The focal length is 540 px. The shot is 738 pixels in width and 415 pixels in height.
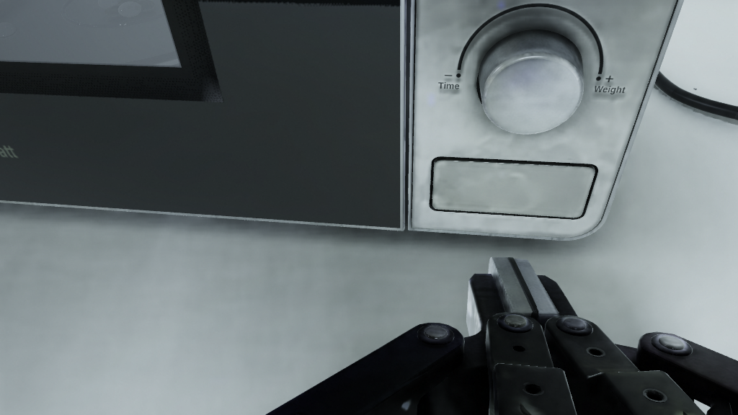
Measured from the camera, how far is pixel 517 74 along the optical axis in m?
0.163

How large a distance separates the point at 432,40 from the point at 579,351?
106mm

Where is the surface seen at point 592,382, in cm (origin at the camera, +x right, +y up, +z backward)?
(4.0, -3.2, -9.8)

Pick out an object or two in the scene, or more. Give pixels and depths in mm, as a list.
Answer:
- black power cable [690, 98]: 306 mm

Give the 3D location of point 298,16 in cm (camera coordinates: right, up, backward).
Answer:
(-2.2, 6.1, -17.2)

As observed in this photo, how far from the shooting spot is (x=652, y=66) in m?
0.170

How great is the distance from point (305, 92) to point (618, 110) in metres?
0.106

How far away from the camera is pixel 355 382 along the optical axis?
0.329ft

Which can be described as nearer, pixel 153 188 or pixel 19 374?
pixel 19 374

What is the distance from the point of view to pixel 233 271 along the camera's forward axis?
0.233 metres

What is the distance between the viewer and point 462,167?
0.674 ft

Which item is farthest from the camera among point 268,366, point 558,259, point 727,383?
point 558,259

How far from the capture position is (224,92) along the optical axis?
196 mm

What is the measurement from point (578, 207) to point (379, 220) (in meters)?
0.079

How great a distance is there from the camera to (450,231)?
0.230 metres

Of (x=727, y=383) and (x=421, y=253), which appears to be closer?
(x=727, y=383)

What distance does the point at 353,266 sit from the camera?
0.233 metres

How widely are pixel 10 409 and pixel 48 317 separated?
1.55 inches
